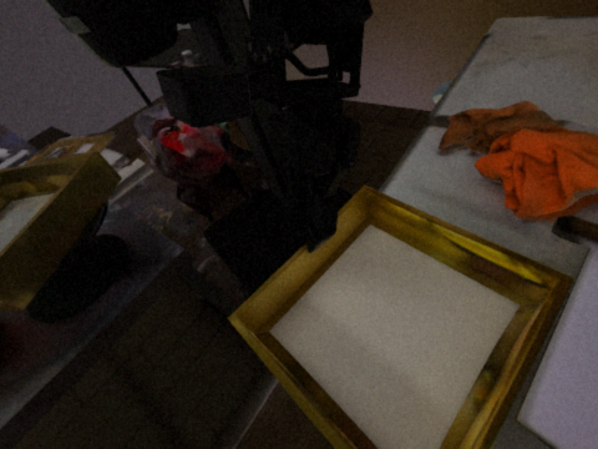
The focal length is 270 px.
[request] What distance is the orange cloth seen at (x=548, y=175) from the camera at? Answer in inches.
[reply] 13.6 in.
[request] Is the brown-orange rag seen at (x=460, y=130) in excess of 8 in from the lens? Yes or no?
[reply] Yes.
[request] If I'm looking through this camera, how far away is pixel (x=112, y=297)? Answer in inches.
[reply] 20.8 in.
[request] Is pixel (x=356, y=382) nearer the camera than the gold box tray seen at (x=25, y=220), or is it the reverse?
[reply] Pixel (x=356, y=382).
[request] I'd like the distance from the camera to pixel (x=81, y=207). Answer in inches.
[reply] 18.7 in.
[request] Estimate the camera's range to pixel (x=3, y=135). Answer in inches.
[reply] 51.9 in.
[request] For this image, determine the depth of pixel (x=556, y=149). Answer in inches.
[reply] 13.8 in.
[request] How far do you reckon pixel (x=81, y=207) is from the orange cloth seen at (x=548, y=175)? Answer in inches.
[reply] 27.8 in.
